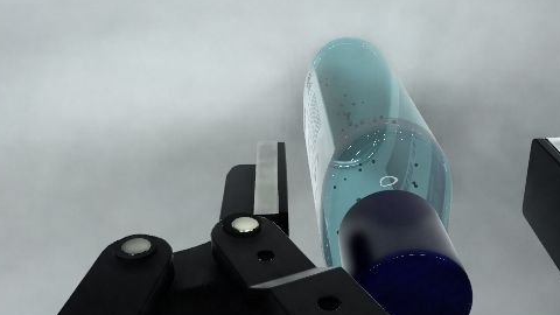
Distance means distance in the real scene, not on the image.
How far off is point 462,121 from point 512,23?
38mm

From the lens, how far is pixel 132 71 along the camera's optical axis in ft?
0.74

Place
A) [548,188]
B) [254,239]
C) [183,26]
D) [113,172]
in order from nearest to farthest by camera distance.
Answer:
[254,239], [548,188], [183,26], [113,172]

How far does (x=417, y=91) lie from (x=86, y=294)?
0.16 m

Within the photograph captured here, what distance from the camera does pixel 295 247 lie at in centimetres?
11.1

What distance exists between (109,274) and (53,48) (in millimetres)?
138

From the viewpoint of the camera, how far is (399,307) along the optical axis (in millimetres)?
129

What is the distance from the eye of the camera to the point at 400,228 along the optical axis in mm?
132

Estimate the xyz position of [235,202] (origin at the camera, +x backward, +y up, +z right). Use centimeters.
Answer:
(-13.7, -0.9, -0.9)

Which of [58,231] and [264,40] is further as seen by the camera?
[58,231]

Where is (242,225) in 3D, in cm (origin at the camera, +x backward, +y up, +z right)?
(-11.5, -1.2, -0.7)

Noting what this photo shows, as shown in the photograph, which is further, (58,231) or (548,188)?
(58,231)

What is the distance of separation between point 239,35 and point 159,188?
0.07m

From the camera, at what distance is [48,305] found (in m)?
0.27

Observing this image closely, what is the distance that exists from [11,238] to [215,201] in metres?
0.08

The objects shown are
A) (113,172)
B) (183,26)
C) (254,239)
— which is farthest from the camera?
(113,172)

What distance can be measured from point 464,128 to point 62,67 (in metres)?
0.14

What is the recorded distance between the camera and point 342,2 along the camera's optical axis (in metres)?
0.22

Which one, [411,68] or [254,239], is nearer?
[254,239]

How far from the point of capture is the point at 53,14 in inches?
8.59

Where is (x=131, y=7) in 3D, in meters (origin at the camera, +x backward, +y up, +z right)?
(-0.217, 0.049, -0.049)

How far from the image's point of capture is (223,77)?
228 millimetres

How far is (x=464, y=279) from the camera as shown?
0.415ft
